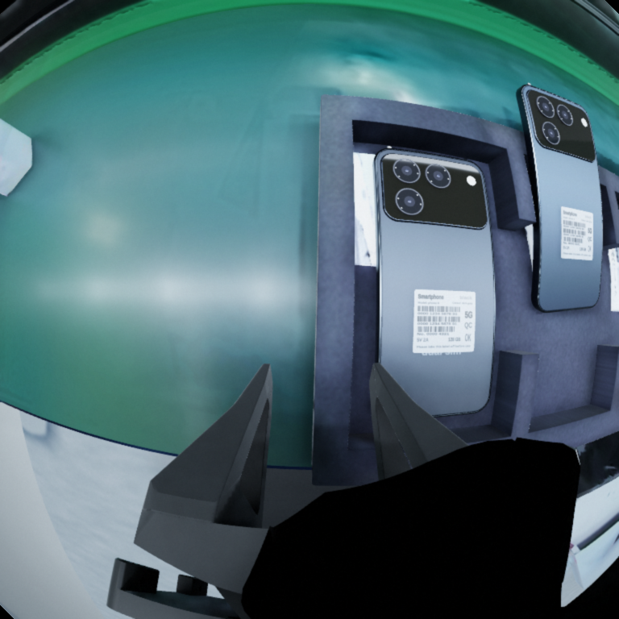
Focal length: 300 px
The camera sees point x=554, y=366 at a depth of 16.1 cm.
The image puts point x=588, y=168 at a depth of 12.8 cm.
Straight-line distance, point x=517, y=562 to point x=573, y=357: 24.3 cm.
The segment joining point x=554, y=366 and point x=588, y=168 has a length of 15.0 cm.
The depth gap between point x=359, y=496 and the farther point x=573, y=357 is 14.6 cm.
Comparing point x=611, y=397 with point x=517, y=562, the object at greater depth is point x=611, y=397.
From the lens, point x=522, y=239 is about 16.2 cm away.
